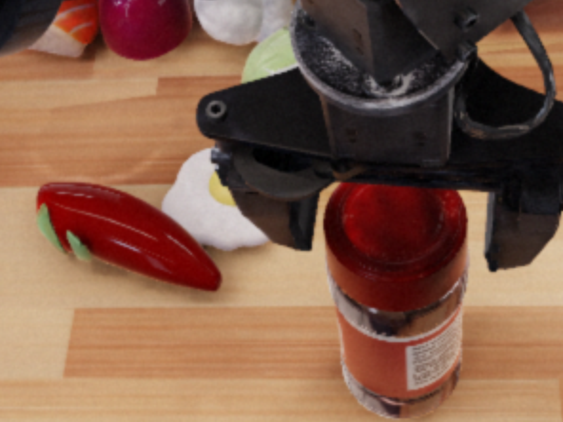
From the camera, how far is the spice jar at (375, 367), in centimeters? 37.9 cm.
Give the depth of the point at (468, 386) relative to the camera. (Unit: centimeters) 41.6 cm.
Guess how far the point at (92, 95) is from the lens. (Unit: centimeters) 51.1 cm.
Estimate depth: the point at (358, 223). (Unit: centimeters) 33.8 cm.
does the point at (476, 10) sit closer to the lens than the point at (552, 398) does Yes.
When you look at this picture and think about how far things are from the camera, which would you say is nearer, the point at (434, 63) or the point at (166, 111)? The point at (434, 63).
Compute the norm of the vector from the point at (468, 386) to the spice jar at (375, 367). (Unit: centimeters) 5.3 cm.
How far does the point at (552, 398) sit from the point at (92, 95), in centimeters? 24.0 cm.
